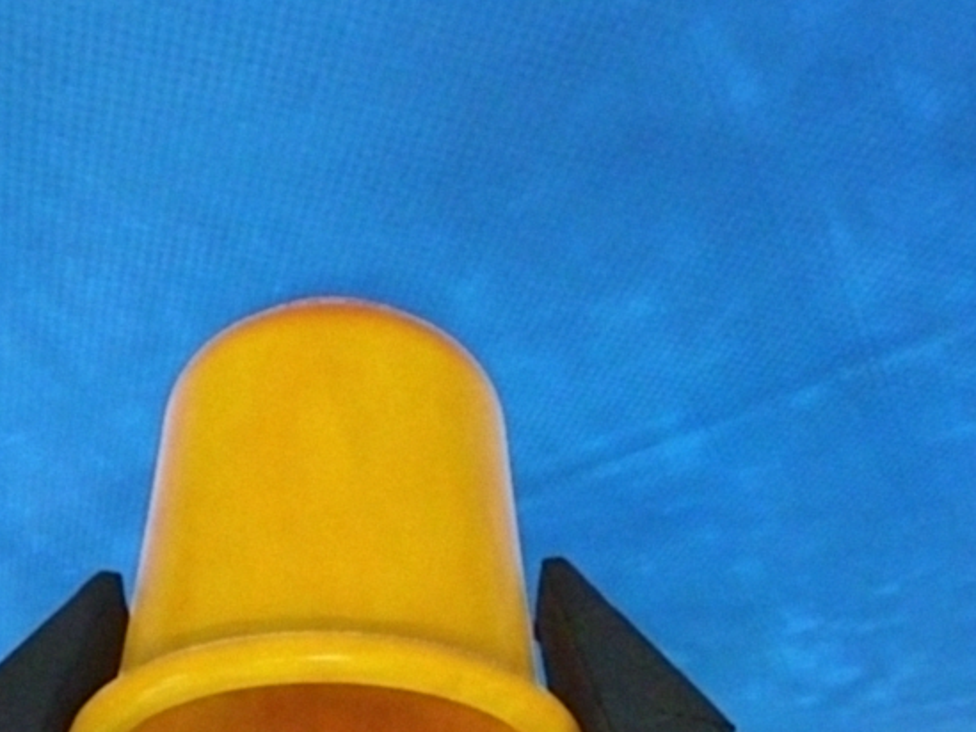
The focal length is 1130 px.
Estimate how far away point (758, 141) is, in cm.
19.1
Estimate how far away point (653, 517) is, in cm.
27.4
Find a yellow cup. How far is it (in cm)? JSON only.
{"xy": [240, 700], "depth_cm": 16.1}
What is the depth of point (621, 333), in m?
0.225
